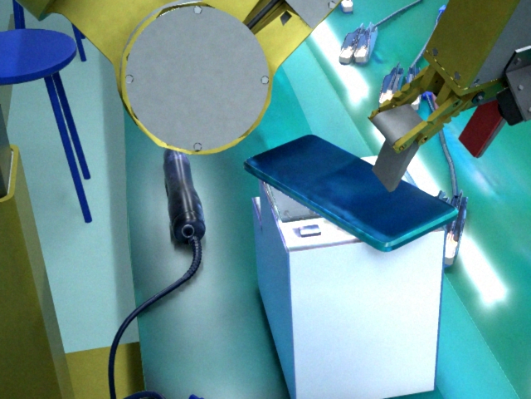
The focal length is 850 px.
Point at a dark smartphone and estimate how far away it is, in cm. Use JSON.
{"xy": [375, 220], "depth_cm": 65.5}
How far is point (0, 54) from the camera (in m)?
2.188
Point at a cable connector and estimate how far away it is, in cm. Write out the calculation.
Pixel: (362, 39)
Opposite edges: (344, 38), (372, 49)
Apparent size = √((372 − 344)² + (49 − 38)²) = 30 px
Real size ≈ 4.8 cm
Distance = focal length × real size ÷ apparent size = 850 × 4.8 ÷ 30 = 136.0 cm
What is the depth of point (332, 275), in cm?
65.8
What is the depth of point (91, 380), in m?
1.471
